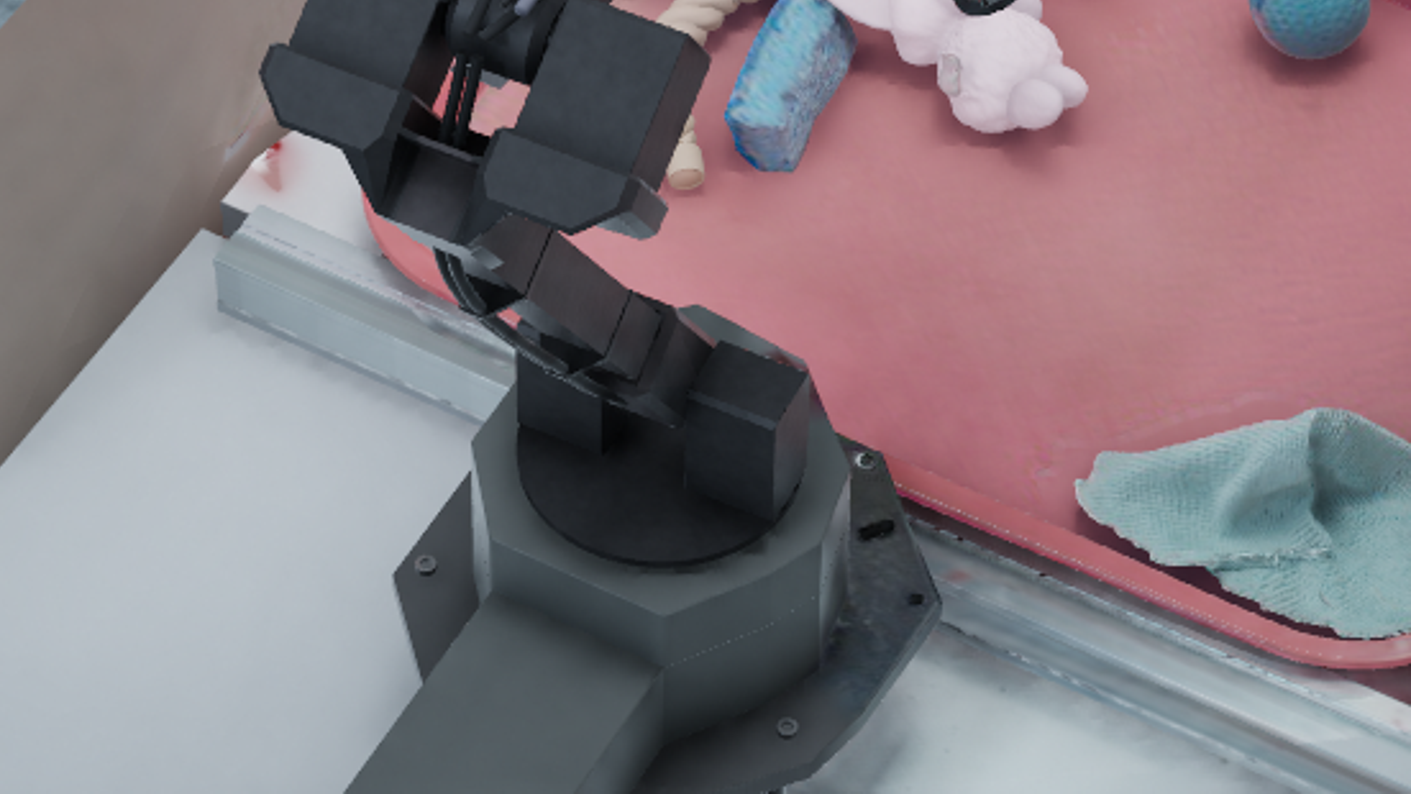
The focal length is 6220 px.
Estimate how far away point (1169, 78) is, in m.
2.122
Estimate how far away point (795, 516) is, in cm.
187.1
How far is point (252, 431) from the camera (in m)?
2.051
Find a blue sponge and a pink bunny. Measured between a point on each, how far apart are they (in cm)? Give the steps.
Blue sponge: at (772, 75), depth ≈ 209.7 cm
Pink bunny: at (999, 96), depth ≈ 208.9 cm
Gap across the image ≈ 7.7 cm
Depth gap = 209.7 - 208.9 = 0.8 cm
Distance = √(gap across the image² + depth gap²) = √(7.7² + 0.8²) = 7.7 cm
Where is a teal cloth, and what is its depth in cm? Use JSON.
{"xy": [1294, 551], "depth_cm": 197.8}
